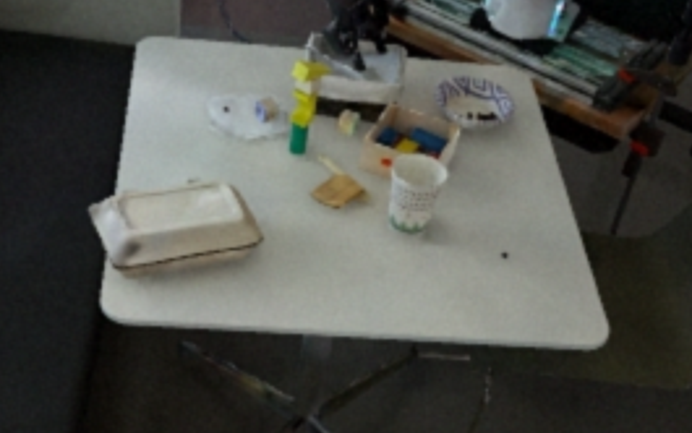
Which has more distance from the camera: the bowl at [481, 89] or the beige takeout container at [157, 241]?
bowl
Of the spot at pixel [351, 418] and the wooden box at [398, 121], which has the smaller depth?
wooden box at [398, 121]
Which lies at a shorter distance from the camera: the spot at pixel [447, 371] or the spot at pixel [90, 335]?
spot at pixel [90, 335]
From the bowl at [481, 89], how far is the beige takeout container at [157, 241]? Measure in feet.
2.6
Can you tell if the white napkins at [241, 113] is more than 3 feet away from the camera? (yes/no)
yes
